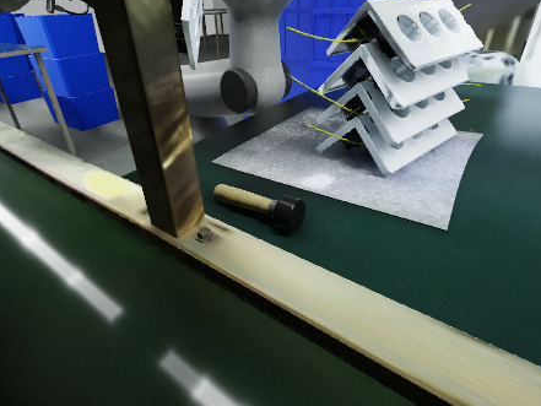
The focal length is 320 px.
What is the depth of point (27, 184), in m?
0.434
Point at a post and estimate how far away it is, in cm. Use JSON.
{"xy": [151, 34], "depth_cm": 22.0}
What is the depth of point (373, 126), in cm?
41.0
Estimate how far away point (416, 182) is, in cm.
38.8
